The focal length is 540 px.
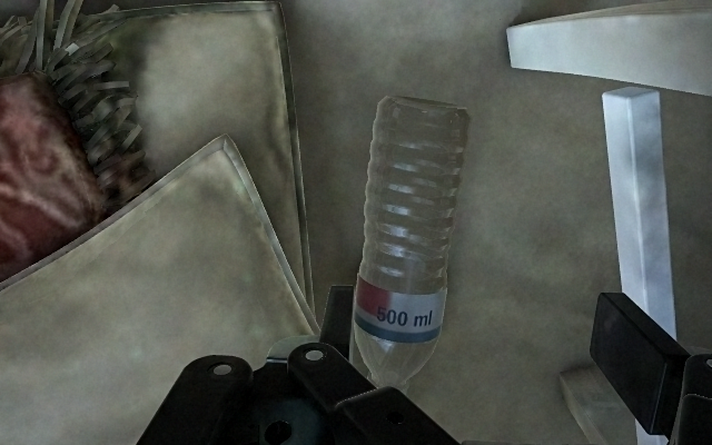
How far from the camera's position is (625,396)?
14.0 centimetres

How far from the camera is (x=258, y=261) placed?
10.13 inches

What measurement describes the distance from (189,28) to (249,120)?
0.193 ft

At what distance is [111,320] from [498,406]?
0.320m

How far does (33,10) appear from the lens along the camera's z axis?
0.311 meters

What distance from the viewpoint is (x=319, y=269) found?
403mm

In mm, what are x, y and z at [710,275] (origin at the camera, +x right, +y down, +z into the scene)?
(266, 40, 405)

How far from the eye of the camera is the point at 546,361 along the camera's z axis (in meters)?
0.423

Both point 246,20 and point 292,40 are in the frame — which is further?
point 292,40

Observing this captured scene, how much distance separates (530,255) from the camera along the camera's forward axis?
391 mm

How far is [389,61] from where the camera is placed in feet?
1.155

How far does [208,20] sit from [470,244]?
22.8 cm

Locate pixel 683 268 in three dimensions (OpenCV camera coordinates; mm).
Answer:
(243, 34, 401)

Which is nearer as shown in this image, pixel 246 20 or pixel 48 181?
pixel 48 181

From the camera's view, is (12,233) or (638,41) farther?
(12,233)

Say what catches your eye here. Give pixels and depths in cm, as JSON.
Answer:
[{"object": "water bottle", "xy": [416, 243], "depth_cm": 32.7}]

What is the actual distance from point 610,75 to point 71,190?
249 mm

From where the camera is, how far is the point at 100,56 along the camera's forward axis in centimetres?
27.8
